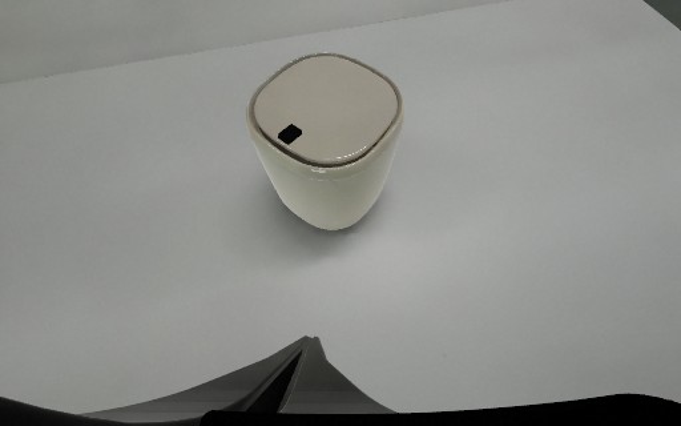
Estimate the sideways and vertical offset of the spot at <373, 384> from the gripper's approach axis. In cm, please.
right 4.3 and down 18.0

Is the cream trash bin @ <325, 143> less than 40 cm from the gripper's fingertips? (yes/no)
yes

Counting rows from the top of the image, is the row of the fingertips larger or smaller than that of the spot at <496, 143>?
larger

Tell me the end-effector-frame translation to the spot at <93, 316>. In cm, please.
left 25.6, down 14.0 and forward 14.8

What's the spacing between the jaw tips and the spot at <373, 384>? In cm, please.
21.0

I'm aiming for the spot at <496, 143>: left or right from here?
right

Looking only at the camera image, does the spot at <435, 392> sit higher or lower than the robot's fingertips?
lower

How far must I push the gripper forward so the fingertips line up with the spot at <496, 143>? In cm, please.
33.0

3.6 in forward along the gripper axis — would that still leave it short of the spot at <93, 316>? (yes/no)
yes

